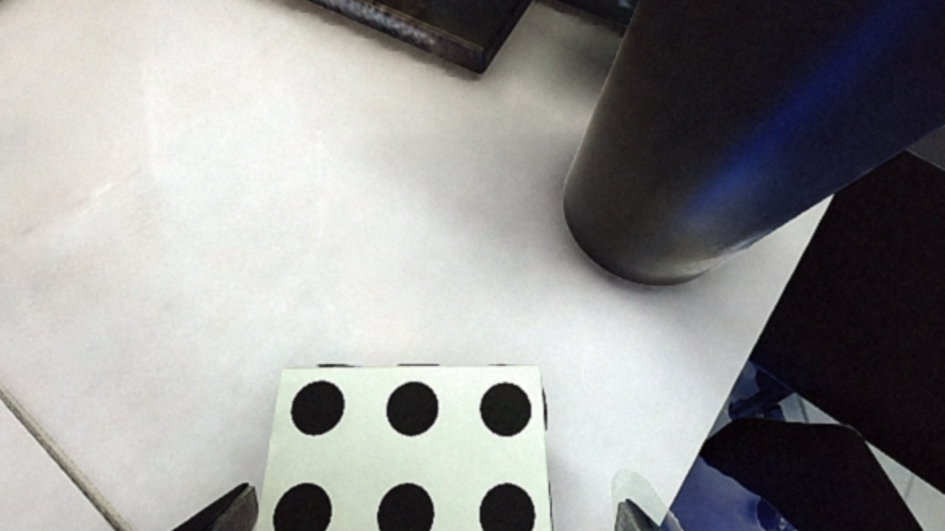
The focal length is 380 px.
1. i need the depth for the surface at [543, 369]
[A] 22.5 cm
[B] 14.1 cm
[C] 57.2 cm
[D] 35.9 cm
B
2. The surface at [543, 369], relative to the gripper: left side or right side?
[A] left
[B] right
B
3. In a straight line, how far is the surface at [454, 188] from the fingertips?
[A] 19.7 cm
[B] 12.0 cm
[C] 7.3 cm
B
